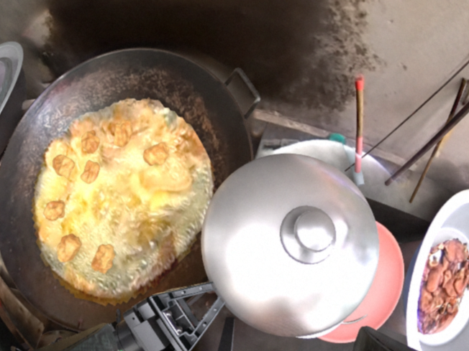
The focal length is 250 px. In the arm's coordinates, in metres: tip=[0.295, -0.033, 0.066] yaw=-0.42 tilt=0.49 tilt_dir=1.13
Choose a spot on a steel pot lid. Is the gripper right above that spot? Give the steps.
Steel pot lid: at (313, 243)
Going straight down, the gripper lands at: (236, 295)
Gap right in the picture ≈ 0.068 m
Gap up in the picture ≈ 0.048 m
Picture right, in the arm's axes = (cos(yaw), sin(yaw)) = (cos(-0.42), sin(-0.42)) = (0.913, -0.408)
Picture up, in the arm's axes = (-sin(yaw), cos(yaw)) = (0.408, 0.913)
Move = gap right × picture right + gap up × picture up = 0.068 × (0.913, -0.408) + 0.048 × (0.408, 0.913) = (0.082, 0.016) m
Target = tip + move = (0.295, -0.033) + (0.082, 0.016) = (0.377, -0.017) m
Distance to move = √(0.082² + 0.016²) = 0.084 m
Lined up (within 0.02 m)? 0.084 ≥ 0.02, so no
